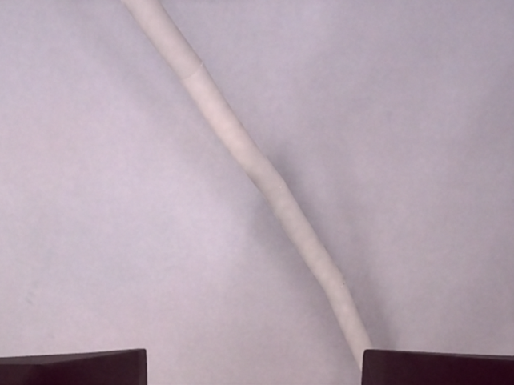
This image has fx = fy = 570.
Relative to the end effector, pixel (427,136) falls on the right.
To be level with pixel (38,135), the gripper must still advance 61 mm.
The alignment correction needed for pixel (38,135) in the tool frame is 65 mm left and 54 mm up.
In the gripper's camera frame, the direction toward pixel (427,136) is up.
